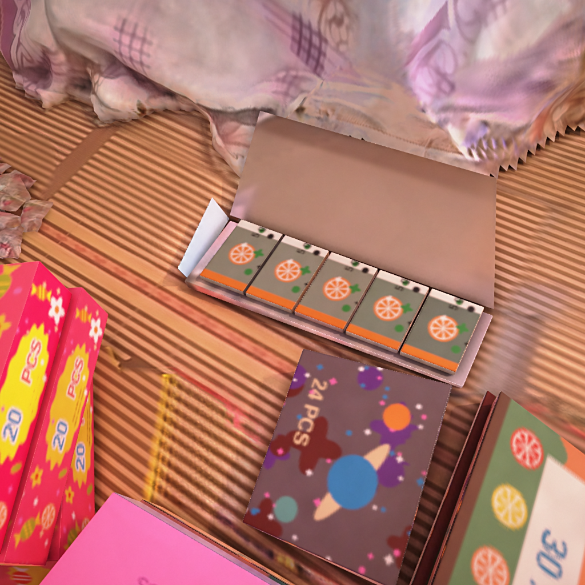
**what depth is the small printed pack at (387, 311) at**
about 48.6 centimetres

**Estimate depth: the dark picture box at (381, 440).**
about 40.5 centimetres

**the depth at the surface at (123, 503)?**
about 35.0 centimetres

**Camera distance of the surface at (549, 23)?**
about 51.4 centimetres

